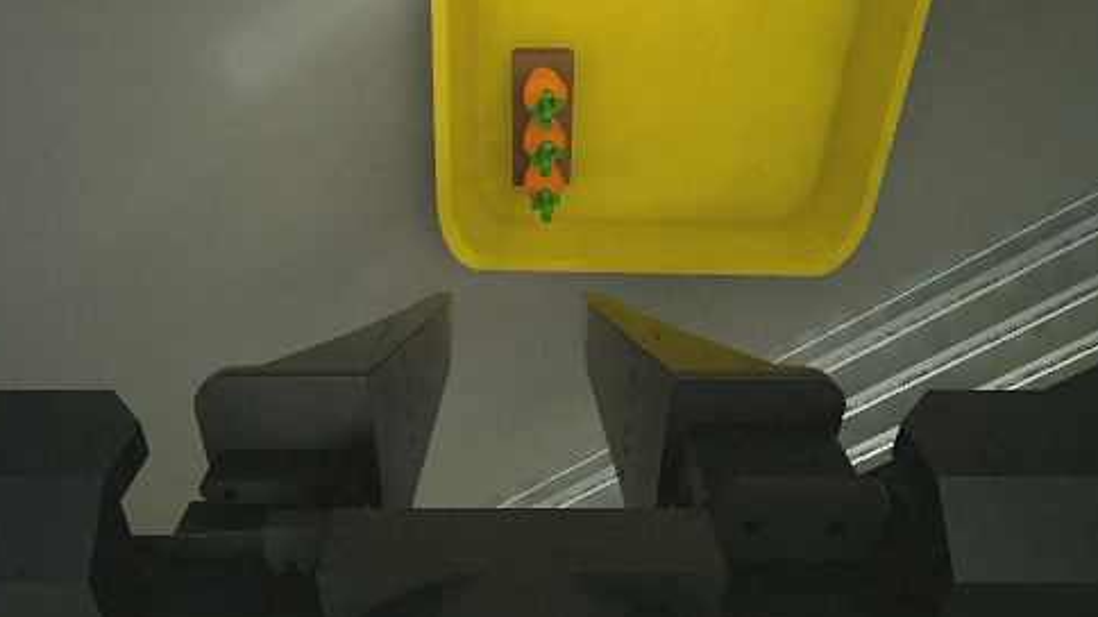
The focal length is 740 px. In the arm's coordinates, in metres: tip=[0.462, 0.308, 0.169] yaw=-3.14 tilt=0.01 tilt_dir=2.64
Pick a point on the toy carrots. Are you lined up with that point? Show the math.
Toy carrots: at (547, 85)
Where the gripper would land: (515, 171)
Gap right in the picture: about 0.010 m
Gap up in the picture: about 0.039 m
Picture right, in the arm's axes = (cos(yaw), sin(yaw)) = (cos(-3.14), sin(-3.14)) = (-1.000, -0.002)
Picture up, in the arm's axes = (-sin(yaw), cos(yaw)) = (0.002, -1.000)
Move = gap right * picture right + gap up * picture up = 0.010 * (-1.000, -0.002) + 0.039 * (0.002, -1.000) = (-0.010, -0.039) m
Target = tip + move = (0.462, 0.308) + (-0.010, -0.039) = (0.452, 0.269) m
Length of the move = sqrt((-0.010)^2 + (-0.039)^2) = 0.040 m
Lined up (within 0.02 m)? 0.040 >= 0.02, so no
